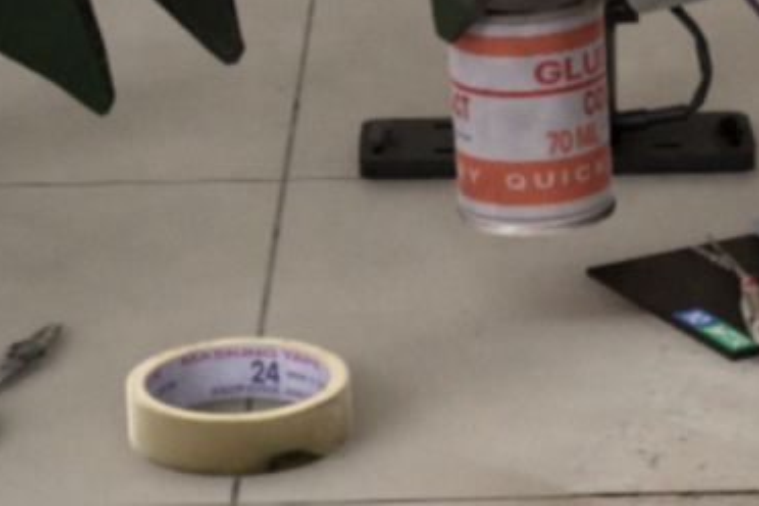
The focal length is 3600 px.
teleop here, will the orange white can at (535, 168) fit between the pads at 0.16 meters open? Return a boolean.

true

